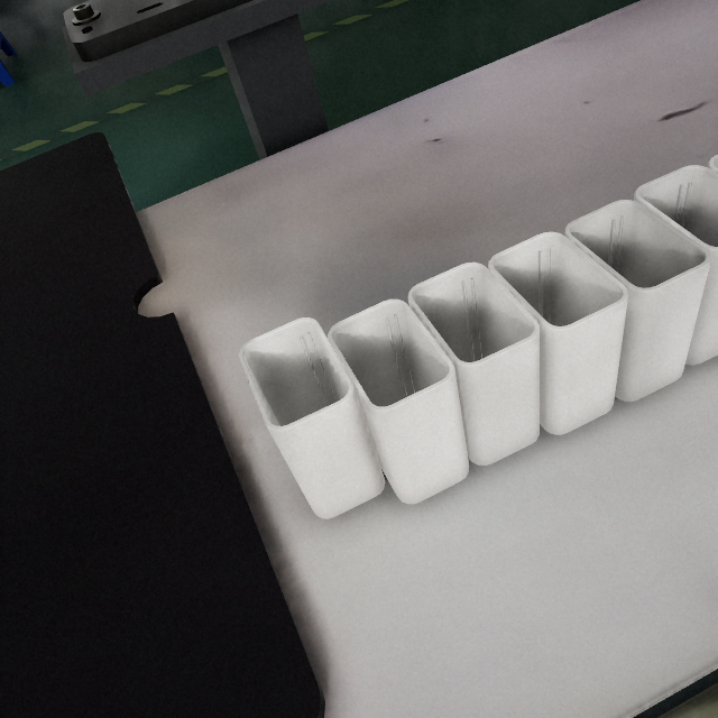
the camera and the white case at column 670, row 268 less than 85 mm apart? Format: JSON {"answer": false}
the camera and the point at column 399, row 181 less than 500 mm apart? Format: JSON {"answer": true}
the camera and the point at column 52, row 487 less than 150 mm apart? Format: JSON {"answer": false}
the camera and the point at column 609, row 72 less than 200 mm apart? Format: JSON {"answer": false}
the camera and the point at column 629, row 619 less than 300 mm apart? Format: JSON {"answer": true}
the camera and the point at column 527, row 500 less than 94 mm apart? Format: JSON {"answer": false}
